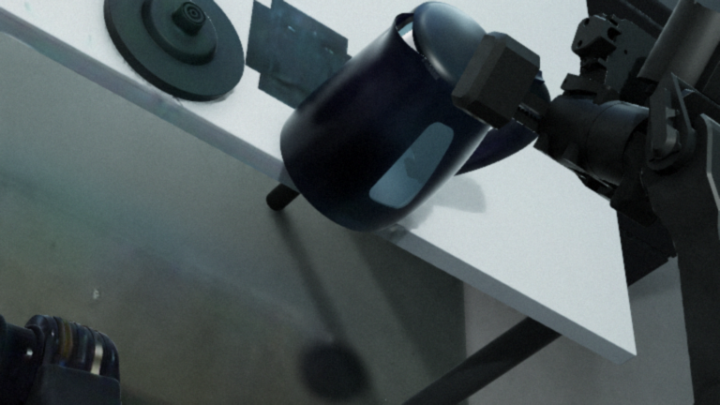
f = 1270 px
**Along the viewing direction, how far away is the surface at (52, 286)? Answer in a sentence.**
Looking through the camera, the surface at (52, 286) is about 1.95 metres away.

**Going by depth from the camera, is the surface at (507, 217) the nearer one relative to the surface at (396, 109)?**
no

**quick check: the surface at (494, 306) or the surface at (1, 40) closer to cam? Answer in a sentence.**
The surface at (494, 306) and the surface at (1, 40) differ in depth, and the closer of them is the surface at (1, 40).

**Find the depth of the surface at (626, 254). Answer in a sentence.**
From the viewpoint of this photo, the surface at (626, 254) is 2.72 metres away.

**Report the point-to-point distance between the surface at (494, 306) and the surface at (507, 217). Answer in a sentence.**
The 3D distance between the surface at (494, 306) and the surface at (507, 217) comes to 1.24 metres.

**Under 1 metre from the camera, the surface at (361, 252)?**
no

